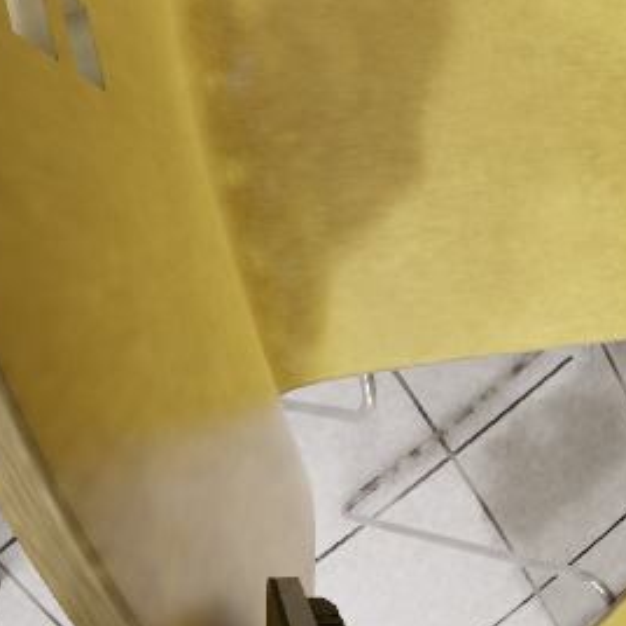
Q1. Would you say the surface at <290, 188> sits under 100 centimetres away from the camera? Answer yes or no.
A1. yes

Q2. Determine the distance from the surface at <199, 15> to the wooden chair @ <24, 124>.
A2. 38.1 centimetres

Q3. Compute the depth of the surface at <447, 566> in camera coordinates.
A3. 102.4 centimetres

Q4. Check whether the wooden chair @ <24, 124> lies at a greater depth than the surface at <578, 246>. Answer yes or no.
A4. no

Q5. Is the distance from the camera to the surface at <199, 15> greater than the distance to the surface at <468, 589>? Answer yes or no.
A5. no

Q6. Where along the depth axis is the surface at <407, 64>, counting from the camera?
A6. 49.4 centimetres

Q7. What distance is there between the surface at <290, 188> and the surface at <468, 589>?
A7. 79.0 centimetres

